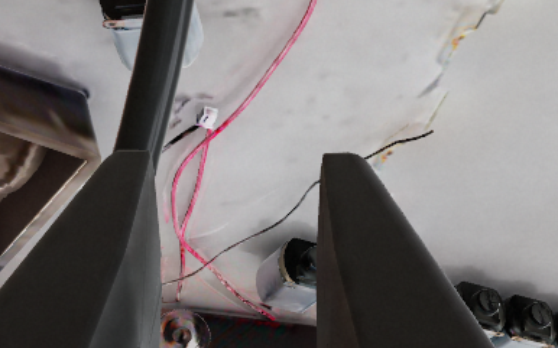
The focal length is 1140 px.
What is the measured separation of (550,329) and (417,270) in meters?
0.31

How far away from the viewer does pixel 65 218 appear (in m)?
0.07

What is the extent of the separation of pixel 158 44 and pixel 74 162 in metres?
0.15

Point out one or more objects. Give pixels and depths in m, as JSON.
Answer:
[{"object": "red wire", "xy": [245, 104], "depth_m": 0.276}]

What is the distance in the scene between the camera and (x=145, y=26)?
12.4 centimetres

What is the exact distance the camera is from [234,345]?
37.3 centimetres

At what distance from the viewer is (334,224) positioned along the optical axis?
0.07 meters

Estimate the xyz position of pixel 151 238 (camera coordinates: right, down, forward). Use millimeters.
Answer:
(-10, 5, 85)

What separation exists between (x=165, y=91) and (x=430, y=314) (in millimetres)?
68

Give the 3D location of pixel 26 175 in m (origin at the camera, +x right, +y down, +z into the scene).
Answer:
(-0.065, 0.000, 0.290)

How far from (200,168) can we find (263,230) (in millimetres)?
36

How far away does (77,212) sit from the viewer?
0.241 ft

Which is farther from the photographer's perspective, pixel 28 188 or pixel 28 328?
pixel 28 188

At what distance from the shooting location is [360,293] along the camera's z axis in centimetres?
6.4

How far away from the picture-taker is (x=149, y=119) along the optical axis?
12.3 cm

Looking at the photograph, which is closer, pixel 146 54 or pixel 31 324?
pixel 31 324

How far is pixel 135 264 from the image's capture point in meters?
0.07
